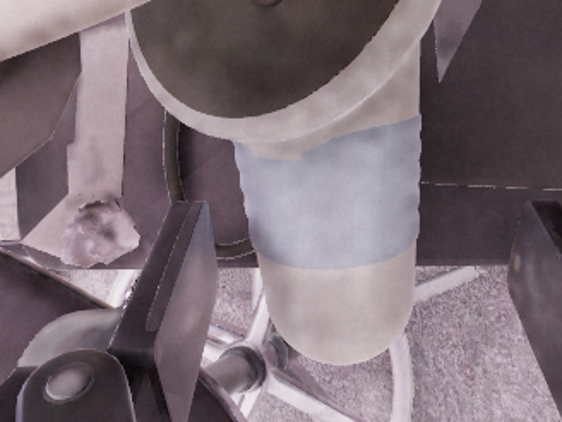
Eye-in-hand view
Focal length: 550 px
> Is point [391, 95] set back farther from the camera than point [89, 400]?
Yes.
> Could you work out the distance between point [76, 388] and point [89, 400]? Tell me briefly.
Best guess: 0.1 inches.
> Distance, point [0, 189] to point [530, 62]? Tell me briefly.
Roughly 56.0 inches in a straight line.
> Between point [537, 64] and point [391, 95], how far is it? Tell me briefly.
Around 2.6 inches, point to point.
